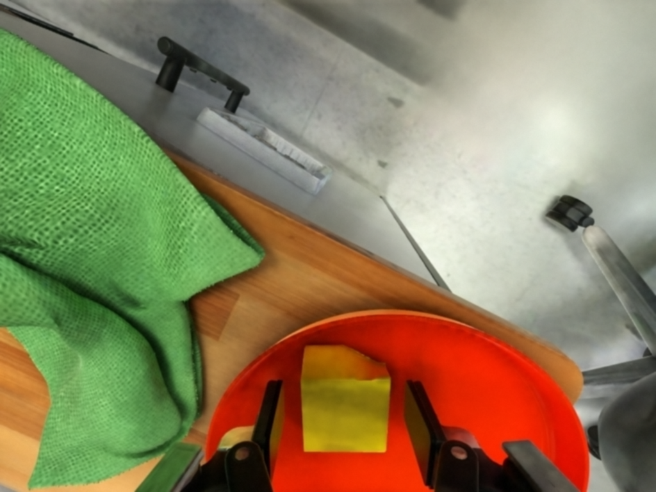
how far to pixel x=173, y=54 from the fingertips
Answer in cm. around 28.9 centimetres
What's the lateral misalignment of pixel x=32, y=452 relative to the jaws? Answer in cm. left 19.0 centimetres
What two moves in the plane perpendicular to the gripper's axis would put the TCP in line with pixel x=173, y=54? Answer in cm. left 13.6 centimetres; up 20.0 centimetres
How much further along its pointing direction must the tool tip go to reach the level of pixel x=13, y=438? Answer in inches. around 1.1 inches
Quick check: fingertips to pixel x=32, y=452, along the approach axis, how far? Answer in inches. around 1.1 inches
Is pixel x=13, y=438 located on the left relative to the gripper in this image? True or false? true
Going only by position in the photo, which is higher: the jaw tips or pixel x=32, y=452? the jaw tips
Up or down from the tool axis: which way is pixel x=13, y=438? down
